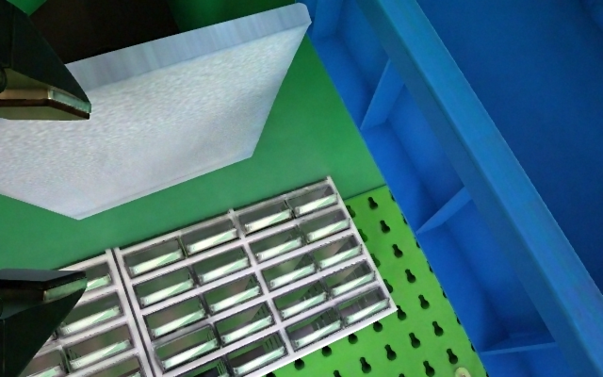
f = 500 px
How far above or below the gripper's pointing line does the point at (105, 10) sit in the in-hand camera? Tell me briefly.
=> Offset is 0.099 metres up.
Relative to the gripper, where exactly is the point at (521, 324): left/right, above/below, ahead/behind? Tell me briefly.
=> You'd move 0.187 metres right, 0.070 metres down and 0.129 metres forward.
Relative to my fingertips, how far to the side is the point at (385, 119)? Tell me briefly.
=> Something like 0.119 metres right.
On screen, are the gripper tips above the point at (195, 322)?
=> Yes.
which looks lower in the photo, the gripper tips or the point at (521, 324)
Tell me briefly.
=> The point at (521, 324) is lower in the photo.
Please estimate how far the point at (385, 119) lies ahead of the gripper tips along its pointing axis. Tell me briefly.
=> The point at (385, 119) is 0.178 metres ahead.
